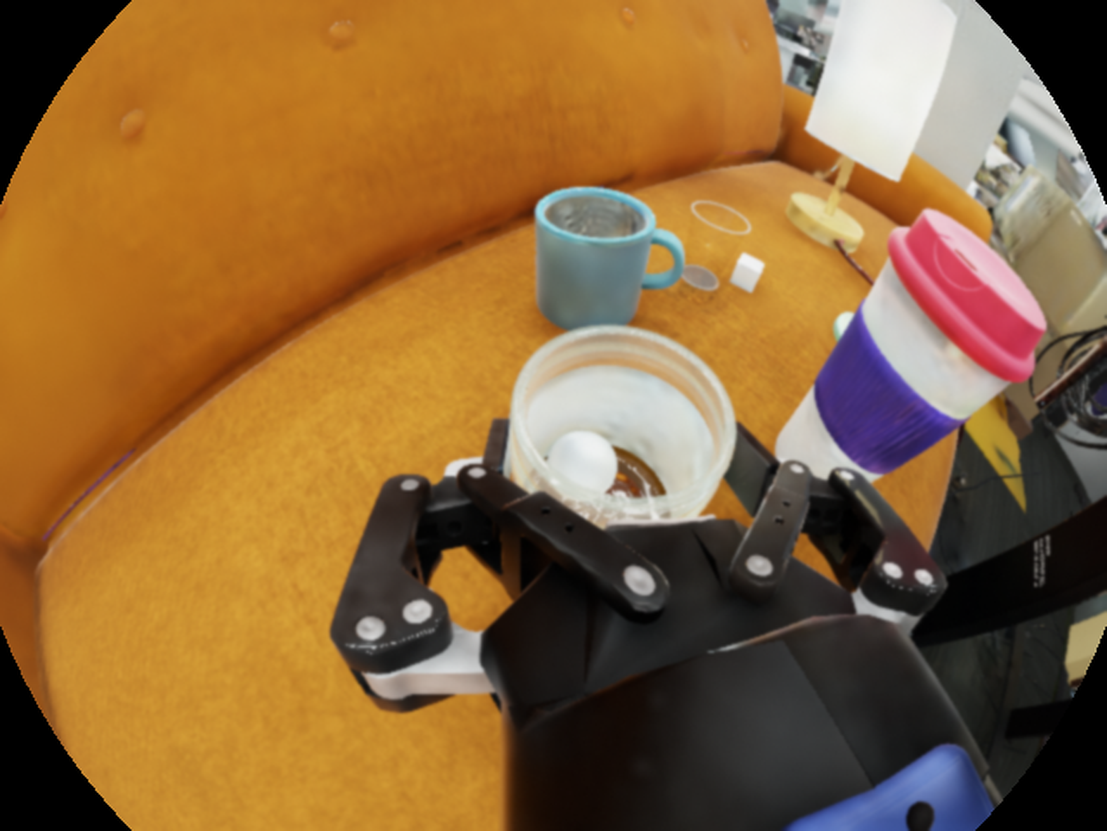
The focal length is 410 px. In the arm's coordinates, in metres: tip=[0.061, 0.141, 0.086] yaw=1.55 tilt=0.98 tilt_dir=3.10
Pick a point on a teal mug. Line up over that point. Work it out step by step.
Teal mug: pixel (573, 288)
Spot straight below the gripper: (602, 462)
Error right in the image ~ -0.011 m
Error up in the image ~ 0.124 m
Image right, in the arm's axes = (cos(yaw), sin(yaw)) = (cos(1.55), sin(1.55)) = (0.021, 1.000)
Image up, in the arm's axes = (-sin(yaw), cos(yaw)) = (-1.000, 0.021)
Move = error right * image right + error up * image up = -0.011 * (0.021, 1.000) + 0.124 * (-1.000, 0.021) = (-0.124, -0.008) m
Target = tip + move = (0.061, 0.141) + (-0.124, -0.008) = (-0.063, 0.133) m
Distance to move = sqrt((-0.124)**2 + (-0.008)**2) = 0.124 m
Lined up before the move (within 0.02 m)? 0.124 >= 0.02, so no
